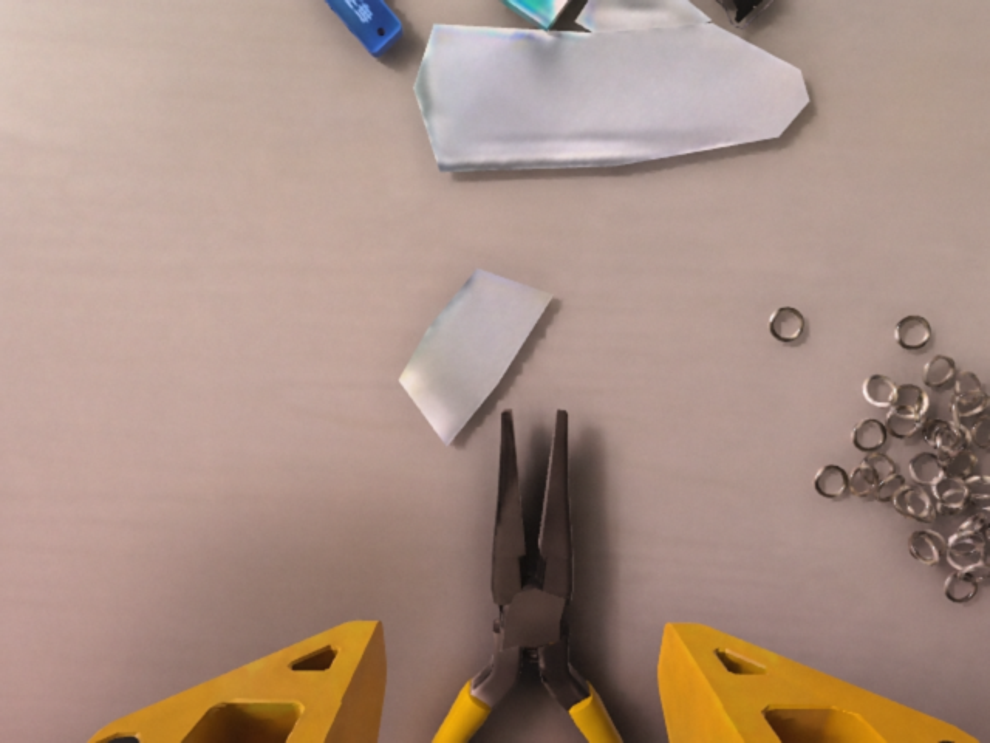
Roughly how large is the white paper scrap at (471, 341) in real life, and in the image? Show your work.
Actual size ≈ 3.5 cm
Edges: (423, 414), (513, 280)
Size in the image = √((513 - 423)² + (414 - 280)²) = 161 px
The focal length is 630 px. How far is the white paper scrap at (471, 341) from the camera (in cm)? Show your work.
Depth = focal length · actual size / size in the image = 630 · 3.5 / 161 = 13.7 cm
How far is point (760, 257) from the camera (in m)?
0.14
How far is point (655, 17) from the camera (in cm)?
12.9
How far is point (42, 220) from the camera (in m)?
0.14
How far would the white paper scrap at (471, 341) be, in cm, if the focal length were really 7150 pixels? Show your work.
Depth = focal length · actual size / size in the image = 7150 · 3.5 / 161 = 155.4 cm
